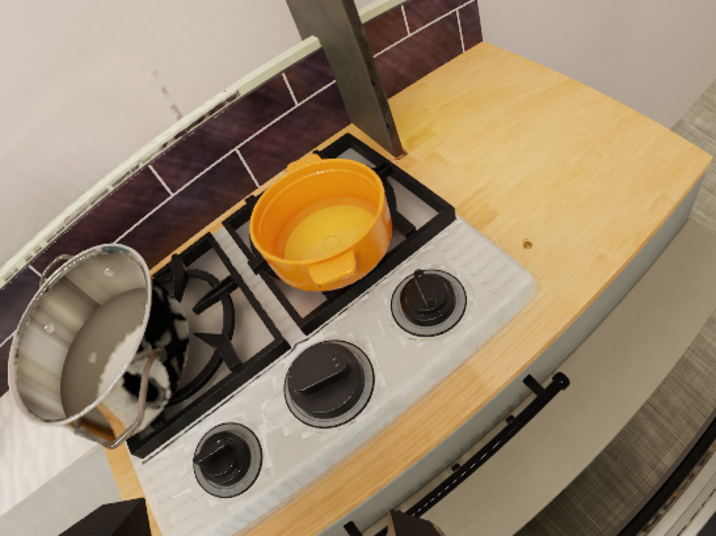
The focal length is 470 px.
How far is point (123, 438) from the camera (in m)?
0.23
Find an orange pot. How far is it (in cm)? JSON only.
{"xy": [327, 219], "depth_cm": 34.2}
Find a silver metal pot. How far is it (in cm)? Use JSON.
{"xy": [131, 362], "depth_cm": 25.9}
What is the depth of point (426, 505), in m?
0.27
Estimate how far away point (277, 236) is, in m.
0.34
